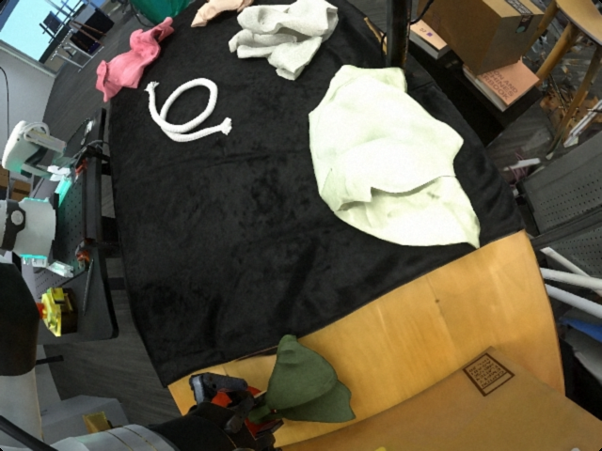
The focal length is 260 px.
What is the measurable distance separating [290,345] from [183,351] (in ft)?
0.666

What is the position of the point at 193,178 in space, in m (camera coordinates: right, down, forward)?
(-0.170, -0.075, 0.377)

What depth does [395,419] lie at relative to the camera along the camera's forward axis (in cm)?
22.5

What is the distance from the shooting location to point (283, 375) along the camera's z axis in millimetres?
244

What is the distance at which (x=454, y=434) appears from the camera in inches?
5.64

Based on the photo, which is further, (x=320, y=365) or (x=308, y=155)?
(x=308, y=155)

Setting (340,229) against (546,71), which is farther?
(546,71)

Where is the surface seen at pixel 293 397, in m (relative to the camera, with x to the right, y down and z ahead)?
(-0.007, 0.179, 0.226)

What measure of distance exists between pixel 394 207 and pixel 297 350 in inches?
7.35

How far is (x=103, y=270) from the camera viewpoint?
16.68 inches

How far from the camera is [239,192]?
0.352 metres

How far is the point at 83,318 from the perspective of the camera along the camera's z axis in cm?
42.4

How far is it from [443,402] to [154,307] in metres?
0.431

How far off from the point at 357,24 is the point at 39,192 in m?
1.110

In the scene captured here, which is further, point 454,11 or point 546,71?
point 546,71

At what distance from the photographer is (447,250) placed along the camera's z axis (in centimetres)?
27.0

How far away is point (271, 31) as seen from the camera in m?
0.325
